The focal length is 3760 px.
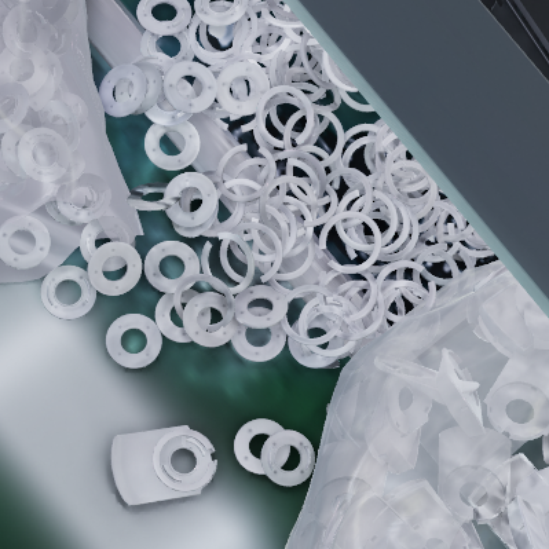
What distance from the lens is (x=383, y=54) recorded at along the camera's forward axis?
6.673 feet

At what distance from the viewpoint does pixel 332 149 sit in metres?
3.125

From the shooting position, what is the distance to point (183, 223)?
10.095 ft

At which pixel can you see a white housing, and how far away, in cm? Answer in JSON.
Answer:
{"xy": [143, 490], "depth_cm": 303.1}

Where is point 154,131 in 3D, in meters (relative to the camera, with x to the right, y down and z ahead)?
(-0.099, -0.118, 3.108)

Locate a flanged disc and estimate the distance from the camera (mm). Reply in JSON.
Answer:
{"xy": [54, 306], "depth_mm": 3075}

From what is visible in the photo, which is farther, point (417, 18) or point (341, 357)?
point (341, 357)

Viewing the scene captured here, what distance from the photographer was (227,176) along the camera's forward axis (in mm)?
3094

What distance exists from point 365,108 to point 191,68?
14.8 centimetres

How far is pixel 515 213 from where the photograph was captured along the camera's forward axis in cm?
201.6

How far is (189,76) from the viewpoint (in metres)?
3.133

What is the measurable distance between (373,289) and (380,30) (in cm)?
104.2

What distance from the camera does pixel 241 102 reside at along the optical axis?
3109mm

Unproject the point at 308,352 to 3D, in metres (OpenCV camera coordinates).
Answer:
(0.028, 0.064, 3.072)

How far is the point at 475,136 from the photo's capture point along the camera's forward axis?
2026 mm

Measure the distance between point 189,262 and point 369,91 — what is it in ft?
3.486

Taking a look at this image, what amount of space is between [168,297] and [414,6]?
106.1 centimetres

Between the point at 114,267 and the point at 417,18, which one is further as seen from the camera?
the point at 114,267
